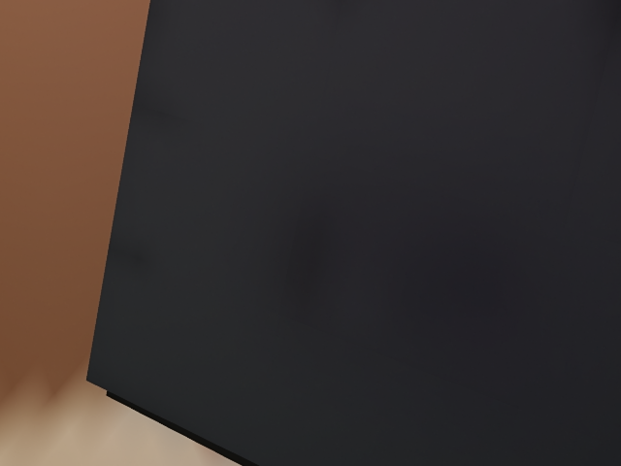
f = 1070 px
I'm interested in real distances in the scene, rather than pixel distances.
[INFO] pixel (138, 408) distance from pixel (258, 465): 73 centimeters.
[INFO] pixel (138, 408) depth estimate: 498 centimeters.
[INFO] distance from camera to pixel (110, 395): 508 centimeters.
[INFO] pixel (207, 445) distance from pixel (191, 434): 10 centimeters.
[INFO] pixel (191, 434) depth from viewpoint: 479 centimeters.
